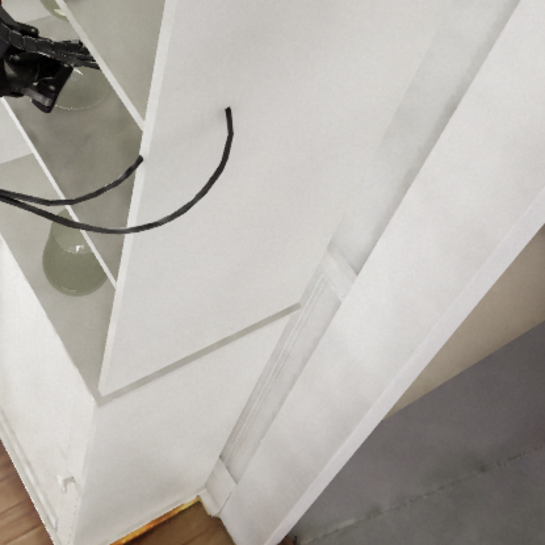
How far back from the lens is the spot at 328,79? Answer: It's 0.79 meters away.
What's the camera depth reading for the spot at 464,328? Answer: I'd say 2.32 meters.
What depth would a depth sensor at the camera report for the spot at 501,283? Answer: Looks like 2.42 meters.
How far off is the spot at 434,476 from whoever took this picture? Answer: Roughly 2.09 meters.
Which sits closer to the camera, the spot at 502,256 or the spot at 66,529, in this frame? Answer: The spot at 502,256 is nearer.
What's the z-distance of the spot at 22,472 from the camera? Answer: Estimated at 1.80 meters.
